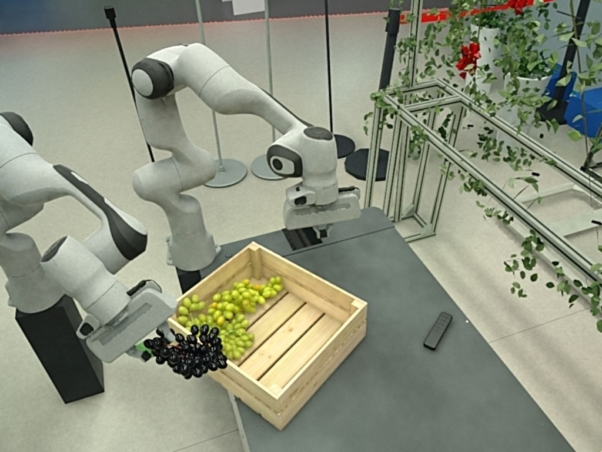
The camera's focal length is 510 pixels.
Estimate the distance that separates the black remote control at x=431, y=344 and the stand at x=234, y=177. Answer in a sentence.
The distance of the black remote control at x=431, y=344 from the stand at x=234, y=177 is about 1.83 m.

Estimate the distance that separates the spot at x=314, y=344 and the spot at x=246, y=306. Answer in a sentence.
The distance of the spot at x=314, y=344 from the spot at x=246, y=306 is about 0.22 m.

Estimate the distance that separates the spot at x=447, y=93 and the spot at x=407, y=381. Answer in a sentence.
The distance of the spot at x=447, y=93 from the spot at x=407, y=381 is about 1.26 m.

